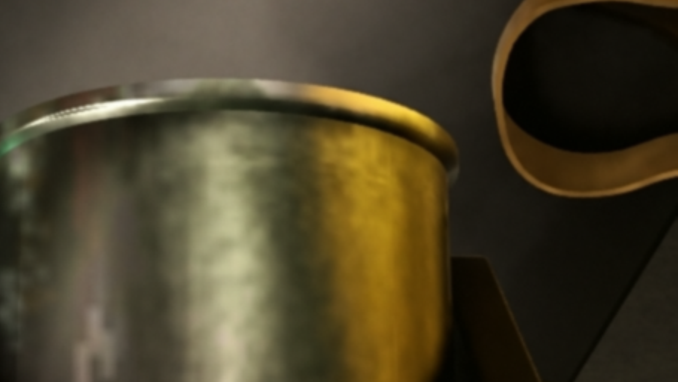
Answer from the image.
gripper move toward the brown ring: 54 mm right / 2 mm up / 48 mm forward
